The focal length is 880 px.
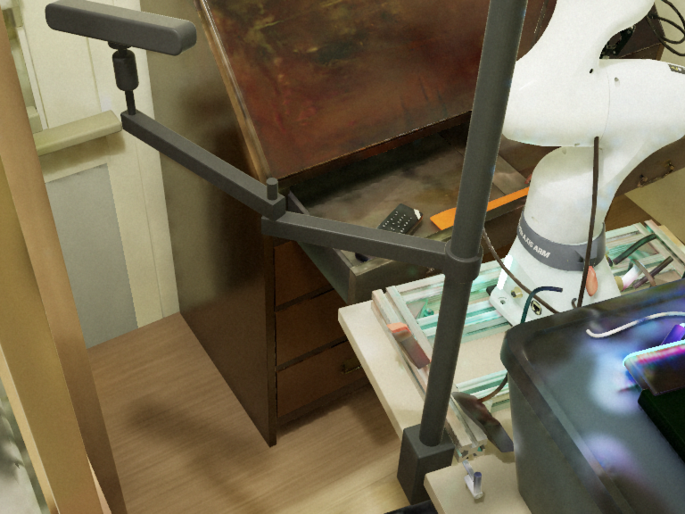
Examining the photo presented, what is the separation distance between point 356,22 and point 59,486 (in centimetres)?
106.2

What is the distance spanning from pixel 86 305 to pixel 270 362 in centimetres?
59.7

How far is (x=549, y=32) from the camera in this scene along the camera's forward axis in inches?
42.60

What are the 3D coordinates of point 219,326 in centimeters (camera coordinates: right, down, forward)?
(-29.3, 16.5, 209.8)

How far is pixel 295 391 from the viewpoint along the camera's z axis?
2.00 m

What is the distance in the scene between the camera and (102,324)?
7.460 feet

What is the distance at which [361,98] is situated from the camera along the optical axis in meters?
1.61

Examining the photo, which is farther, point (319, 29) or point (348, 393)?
point (348, 393)

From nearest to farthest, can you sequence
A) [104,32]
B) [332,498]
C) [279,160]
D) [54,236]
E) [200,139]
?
[104,32], [54,236], [279,160], [200,139], [332,498]

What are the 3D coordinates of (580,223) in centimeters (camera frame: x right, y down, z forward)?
(31.9, -4.5, 119.3)

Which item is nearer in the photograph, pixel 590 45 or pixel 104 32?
pixel 104 32

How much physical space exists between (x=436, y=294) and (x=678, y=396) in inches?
18.53

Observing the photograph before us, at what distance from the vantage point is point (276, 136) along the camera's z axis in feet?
5.04

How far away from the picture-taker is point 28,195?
38.20 inches

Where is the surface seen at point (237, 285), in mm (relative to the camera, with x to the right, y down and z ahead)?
(-222, 60, 1860)

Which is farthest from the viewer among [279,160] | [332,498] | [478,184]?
[332,498]

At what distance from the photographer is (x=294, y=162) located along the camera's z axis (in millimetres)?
1547

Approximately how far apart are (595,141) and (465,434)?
40.7 cm

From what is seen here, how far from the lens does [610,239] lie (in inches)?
57.25

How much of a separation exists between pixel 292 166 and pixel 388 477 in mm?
865

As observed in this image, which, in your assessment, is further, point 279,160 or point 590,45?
point 279,160

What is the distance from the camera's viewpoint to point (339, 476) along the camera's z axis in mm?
2048

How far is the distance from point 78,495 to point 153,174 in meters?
1.30
